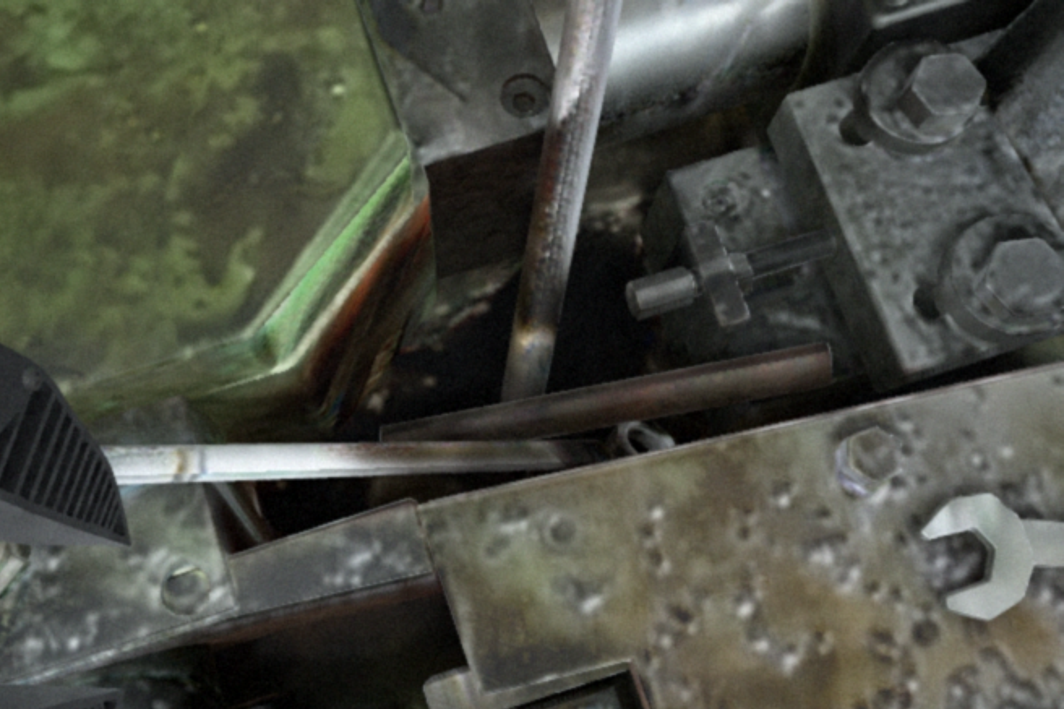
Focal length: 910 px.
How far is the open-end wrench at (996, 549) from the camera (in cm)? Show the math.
Physical span ≈ 3.3 cm
Edges: (978, 493), (1015, 603)
Apparent span = √((1015 − 978)² + (603 − 493)²) = 116 px
Distance from the camera = focal length × physical span / apparent span = 910 × 3.3 / 116 = 25.9 cm
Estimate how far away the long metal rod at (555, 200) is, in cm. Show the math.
Physical span ≈ 1.7 cm
Edges: (533, 196), (582, 206)
Apparent span = √((582 − 533)² + (206 − 196)²) = 50 px
Distance from the camera = focal length × physical span / apparent span = 910 × 1.7 / 50 = 30.9 cm
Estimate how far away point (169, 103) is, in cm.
27.8
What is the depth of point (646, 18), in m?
0.337
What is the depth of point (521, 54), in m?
0.316
